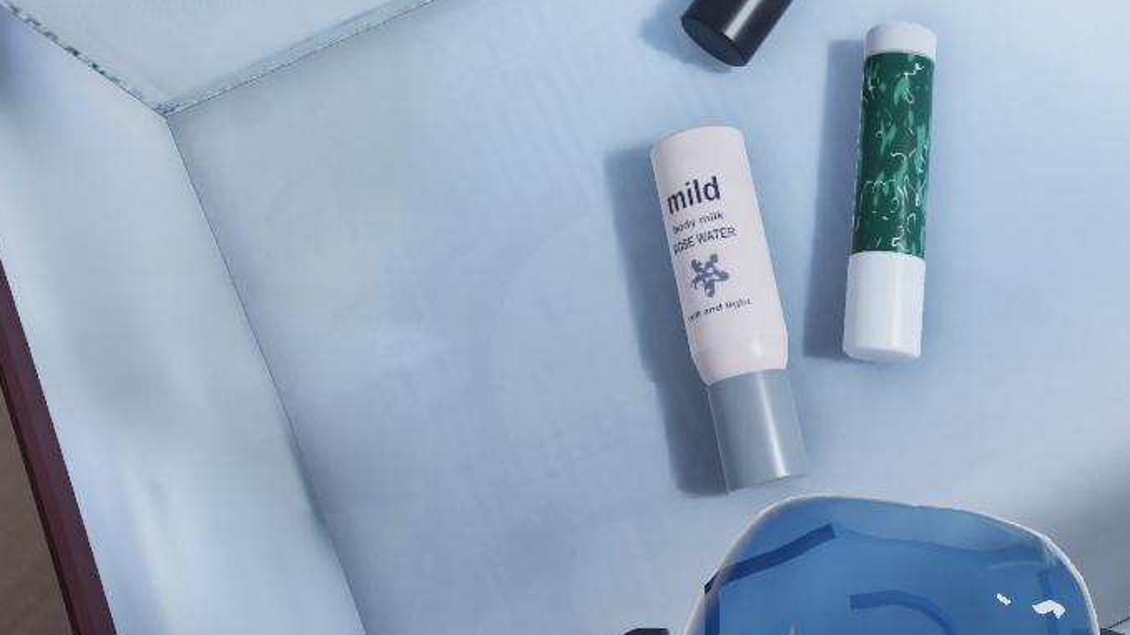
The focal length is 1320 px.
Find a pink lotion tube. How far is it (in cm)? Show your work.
Position in the image: (710, 200)
Endpoints: (691, 126), (745, 373)
Apparent span = √((745 − 691)² + (373 − 126)²) = 253 px
Physical span ≈ 5.1 cm
Depth = focal length × physical span ÷ apparent span = 1320 × 5.1 ÷ 253 = 26.6 cm
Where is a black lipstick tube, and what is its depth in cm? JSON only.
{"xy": [753, 10], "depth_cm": 27.8}
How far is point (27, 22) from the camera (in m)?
0.24
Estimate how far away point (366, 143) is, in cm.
29.1
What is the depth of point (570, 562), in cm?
26.4
